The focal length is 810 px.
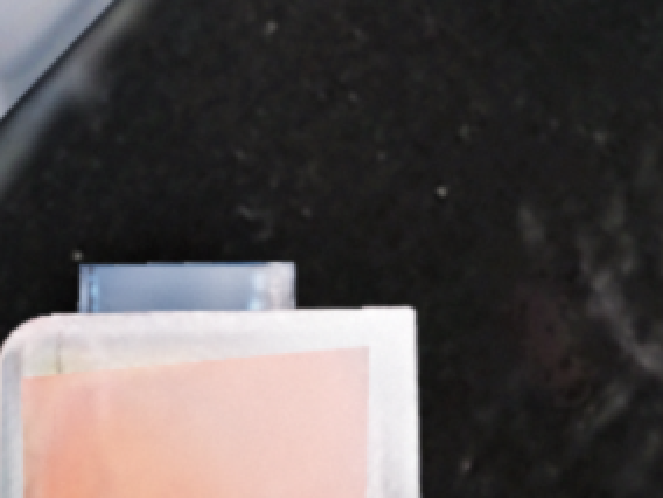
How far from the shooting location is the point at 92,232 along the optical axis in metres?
0.213

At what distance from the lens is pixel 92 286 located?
0.593ft

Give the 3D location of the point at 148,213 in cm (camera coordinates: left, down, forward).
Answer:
(5.0, -1.0, 21.7)

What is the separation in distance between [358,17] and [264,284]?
0.299ft

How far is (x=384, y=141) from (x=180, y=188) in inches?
2.30

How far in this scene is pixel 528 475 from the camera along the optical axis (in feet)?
0.763

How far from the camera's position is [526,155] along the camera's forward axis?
0.242 metres

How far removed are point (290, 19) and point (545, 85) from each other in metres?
0.075

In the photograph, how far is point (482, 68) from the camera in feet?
0.794

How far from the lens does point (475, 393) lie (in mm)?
232

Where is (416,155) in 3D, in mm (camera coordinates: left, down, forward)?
(-23, -26, 235)

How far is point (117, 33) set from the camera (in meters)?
0.220

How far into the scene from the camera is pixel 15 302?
0.678 ft

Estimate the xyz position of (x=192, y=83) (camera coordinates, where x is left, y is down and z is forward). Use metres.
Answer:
(0.039, -0.046, 0.223)

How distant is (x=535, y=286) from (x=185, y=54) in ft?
0.385

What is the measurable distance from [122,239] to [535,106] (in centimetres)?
12.3

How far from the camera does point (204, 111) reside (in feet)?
0.733

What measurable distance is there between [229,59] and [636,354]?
14.2cm
